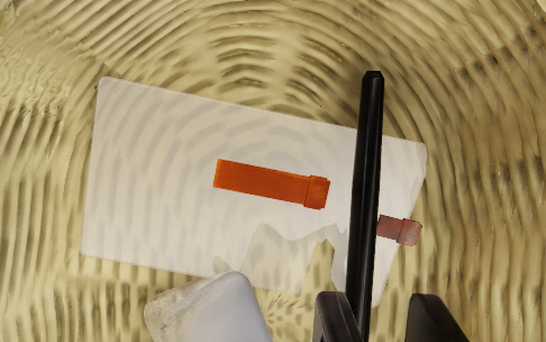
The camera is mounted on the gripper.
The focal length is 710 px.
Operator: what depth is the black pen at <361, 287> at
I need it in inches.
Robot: Maybe 7 in.
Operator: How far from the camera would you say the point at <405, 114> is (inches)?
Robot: Estimated at 8 in.
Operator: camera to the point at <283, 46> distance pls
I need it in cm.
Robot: Roughly 19 cm.
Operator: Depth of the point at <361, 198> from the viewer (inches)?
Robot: Its depth is about 7 in.
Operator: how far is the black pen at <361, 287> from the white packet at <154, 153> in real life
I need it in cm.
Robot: About 7 cm apart.
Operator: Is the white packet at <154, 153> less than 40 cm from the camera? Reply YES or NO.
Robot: YES
